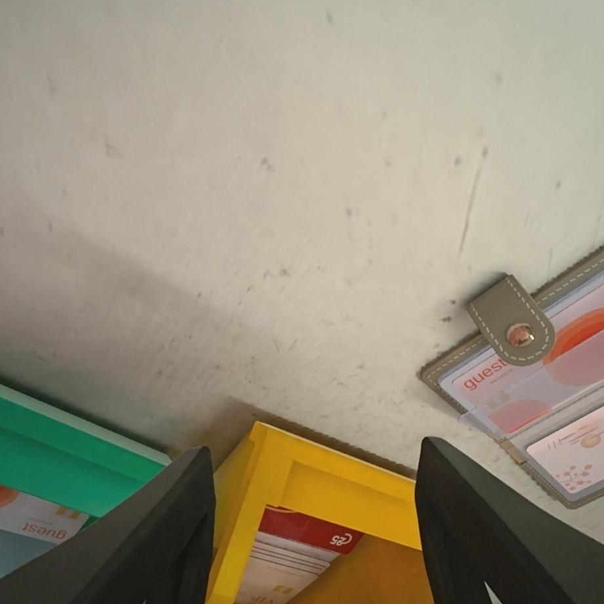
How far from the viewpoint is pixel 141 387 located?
0.718ft

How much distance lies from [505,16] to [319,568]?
29.5cm

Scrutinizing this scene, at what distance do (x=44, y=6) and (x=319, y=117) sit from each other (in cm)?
8.4

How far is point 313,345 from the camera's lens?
0.209m

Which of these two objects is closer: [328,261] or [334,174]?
[334,174]

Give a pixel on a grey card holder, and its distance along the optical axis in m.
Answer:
(514, 332), 0.172 m

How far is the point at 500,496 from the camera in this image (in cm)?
6.9

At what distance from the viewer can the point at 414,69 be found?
0.146m

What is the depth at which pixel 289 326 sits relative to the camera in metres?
0.202

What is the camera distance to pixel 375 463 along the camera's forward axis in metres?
0.259

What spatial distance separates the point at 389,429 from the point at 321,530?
77 mm

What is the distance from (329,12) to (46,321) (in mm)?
158

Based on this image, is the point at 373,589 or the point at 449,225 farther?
the point at 373,589

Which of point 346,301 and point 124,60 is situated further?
point 346,301

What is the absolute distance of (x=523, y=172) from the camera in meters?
0.166

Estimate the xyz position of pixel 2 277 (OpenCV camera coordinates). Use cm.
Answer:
(-11.6, -0.9, 18.3)

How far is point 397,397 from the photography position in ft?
0.754

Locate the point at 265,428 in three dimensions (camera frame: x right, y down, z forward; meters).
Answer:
(-0.015, 0.054, 0.197)
